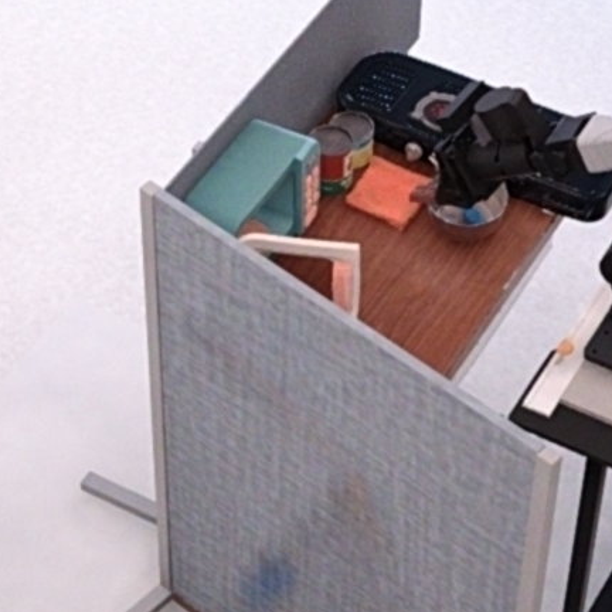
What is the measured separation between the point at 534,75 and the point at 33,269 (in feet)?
3.616

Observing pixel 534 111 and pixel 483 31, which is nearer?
pixel 534 111

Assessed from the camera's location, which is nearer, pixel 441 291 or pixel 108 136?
pixel 441 291

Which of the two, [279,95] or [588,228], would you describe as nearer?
[279,95]

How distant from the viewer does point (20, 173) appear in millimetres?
4466

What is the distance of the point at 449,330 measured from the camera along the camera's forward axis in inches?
127.42

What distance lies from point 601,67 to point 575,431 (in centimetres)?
171.4

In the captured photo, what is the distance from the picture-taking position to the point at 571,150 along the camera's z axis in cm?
302.9

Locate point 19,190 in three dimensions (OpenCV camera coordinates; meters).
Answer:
(-0.542, -0.218, 4.435)

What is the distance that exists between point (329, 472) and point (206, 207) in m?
0.400

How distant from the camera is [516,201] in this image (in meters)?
3.410

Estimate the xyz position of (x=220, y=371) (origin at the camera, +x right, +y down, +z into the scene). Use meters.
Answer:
(-0.119, 0.092, 3.277)

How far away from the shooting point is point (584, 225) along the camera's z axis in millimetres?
4390

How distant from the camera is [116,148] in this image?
14.822ft

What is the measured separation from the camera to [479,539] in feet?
9.992

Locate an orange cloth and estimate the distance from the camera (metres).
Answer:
[381, 191], 3.406 metres

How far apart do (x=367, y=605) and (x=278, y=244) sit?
22.35 inches

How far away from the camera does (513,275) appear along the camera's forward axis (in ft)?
10.801
